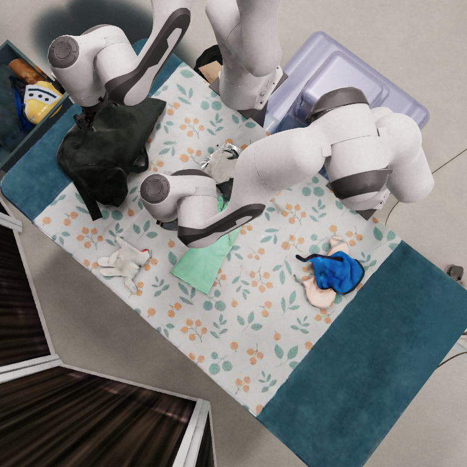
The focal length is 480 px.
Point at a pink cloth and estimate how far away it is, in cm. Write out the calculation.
Pixel: (319, 301)
Edges: (294, 274), (332, 305)
Size in pixels = √((332 - 294)² + (305 - 274)²) = 49 px
Actual size ≈ 14.9 cm
Distance from the camera = focal length × actual size / size in pixels = 480 × 14.9 / 49 = 146.0 cm
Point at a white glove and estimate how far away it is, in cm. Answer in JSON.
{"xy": [124, 264], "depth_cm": 148.0}
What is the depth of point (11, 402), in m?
1.379
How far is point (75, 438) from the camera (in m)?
1.215
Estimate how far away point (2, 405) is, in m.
1.323
